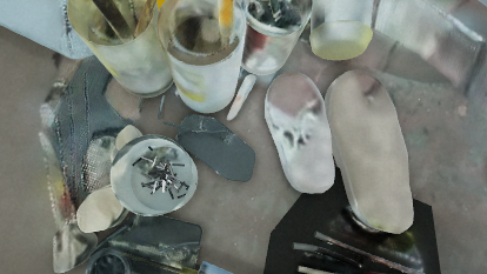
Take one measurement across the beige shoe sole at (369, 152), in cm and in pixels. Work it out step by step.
Physical size: about 19.8 cm
Opposite edges: (348, 71), (391, 232)
Apparent size = sqrt((391 - 348)^2 + (232 - 71)^2) = 167 px
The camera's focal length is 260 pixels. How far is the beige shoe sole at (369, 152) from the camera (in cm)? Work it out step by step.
Distance = focal length * physical size / apparent size = 260 * 19.8 / 167 = 30.8 cm
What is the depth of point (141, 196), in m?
0.322
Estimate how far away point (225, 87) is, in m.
0.266
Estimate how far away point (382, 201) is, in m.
0.294
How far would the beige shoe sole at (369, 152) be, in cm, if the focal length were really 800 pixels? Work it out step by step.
Distance = focal length * physical size / apparent size = 800 * 19.8 / 167 = 94.9 cm
